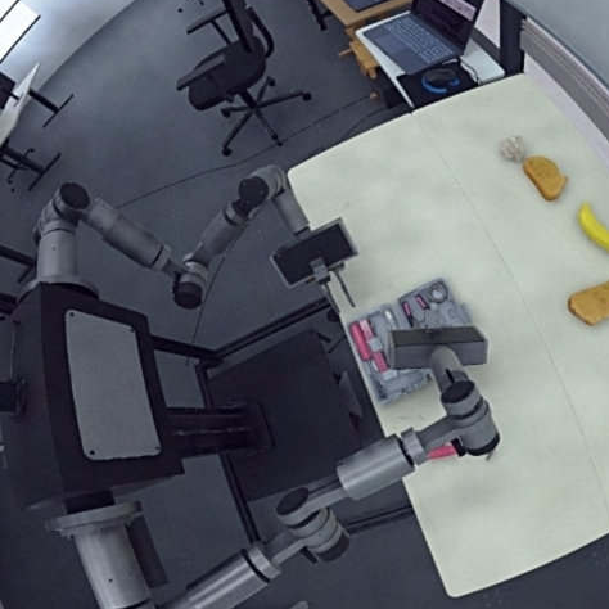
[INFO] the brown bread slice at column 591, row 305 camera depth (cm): 63.1
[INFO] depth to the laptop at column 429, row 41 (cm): 105.5
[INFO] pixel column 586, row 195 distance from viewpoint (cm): 70.3
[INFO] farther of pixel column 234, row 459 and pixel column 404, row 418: pixel column 234, row 459
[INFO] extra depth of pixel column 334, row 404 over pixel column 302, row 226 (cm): 50.0
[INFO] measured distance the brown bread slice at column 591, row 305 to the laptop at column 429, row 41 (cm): 103.5
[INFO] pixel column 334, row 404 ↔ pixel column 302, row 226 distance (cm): 70.0
